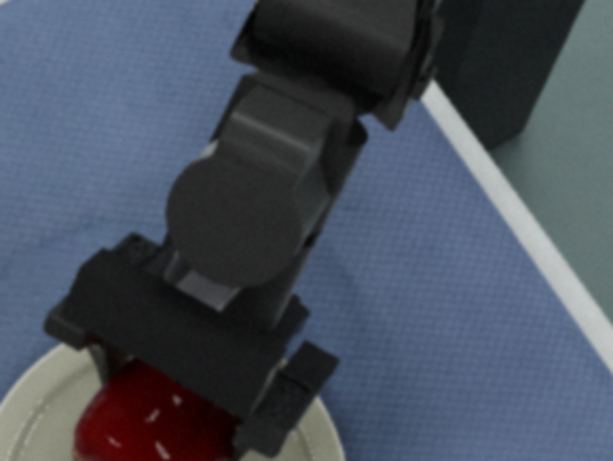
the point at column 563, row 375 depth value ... 96 centimeters
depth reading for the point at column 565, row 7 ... 156 centimeters
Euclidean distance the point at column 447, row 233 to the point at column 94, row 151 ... 21 centimeters
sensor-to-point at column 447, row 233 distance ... 98 centimeters
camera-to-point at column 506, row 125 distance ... 179 centimeters
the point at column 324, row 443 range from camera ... 91 centimeters
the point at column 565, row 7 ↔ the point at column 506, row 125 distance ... 26 centimeters
